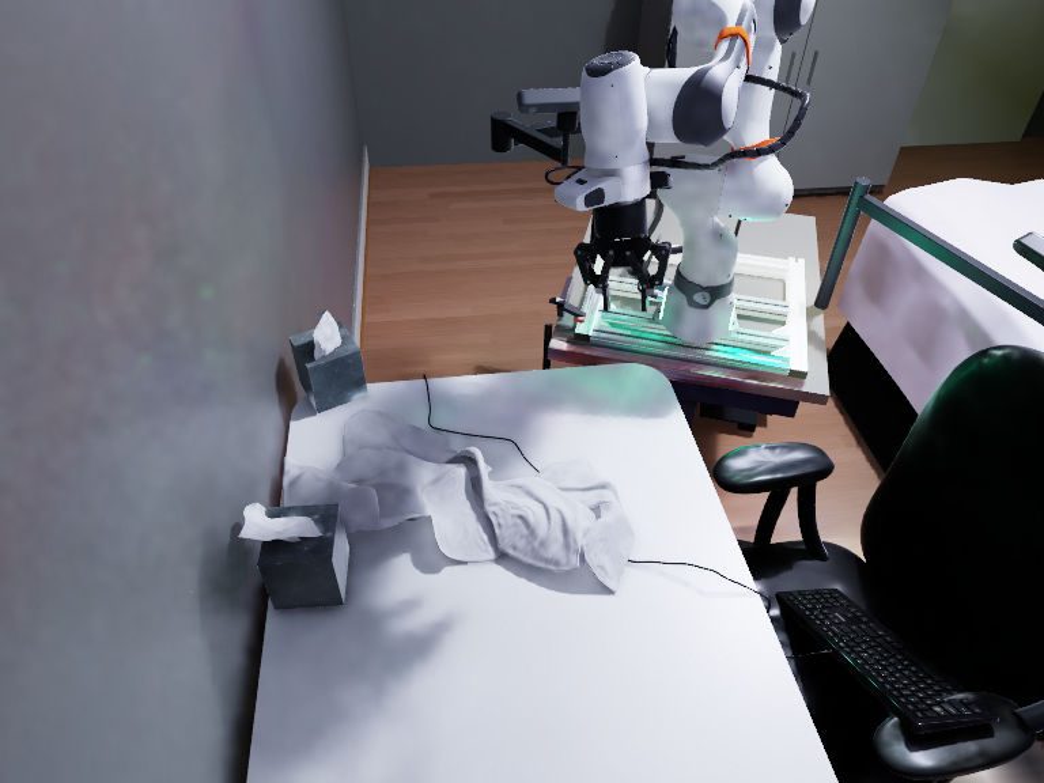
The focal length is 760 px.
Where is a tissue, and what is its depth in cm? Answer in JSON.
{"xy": [280, 526], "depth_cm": 116.8}
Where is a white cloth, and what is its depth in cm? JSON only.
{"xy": [371, 471], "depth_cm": 138.4}
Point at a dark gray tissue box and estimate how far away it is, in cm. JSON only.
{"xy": [284, 570], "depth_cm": 114.4}
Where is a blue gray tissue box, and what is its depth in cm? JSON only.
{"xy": [336, 384], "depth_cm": 152.3}
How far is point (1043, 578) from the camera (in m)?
1.23
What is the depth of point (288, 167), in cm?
178.6
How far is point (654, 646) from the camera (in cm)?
117.6
